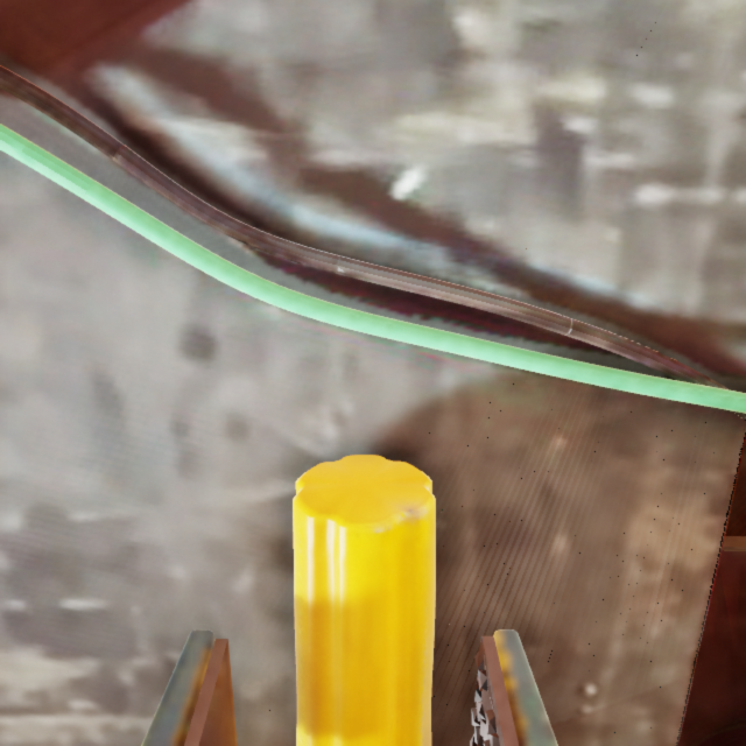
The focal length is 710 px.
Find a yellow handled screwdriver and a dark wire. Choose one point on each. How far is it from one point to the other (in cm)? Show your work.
Yellow handled screwdriver: at (367, 701), depth ≈ 11.3 cm
Dark wire: at (333, 260), depth ≈ 11.0 cm
Difference across the image ≈ 7.0 cm
Depth difference = 11.3 − 11.0 = 0.3 cm
Distance = √(difference across the image² + depth difference²) = √(7.0² + 0.3²) = 7.0 cm
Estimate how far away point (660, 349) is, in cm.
11.8
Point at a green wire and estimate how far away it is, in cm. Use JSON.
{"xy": [129, 210], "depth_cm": 10.2}
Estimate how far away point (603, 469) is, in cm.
12.6
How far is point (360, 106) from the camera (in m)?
0.105
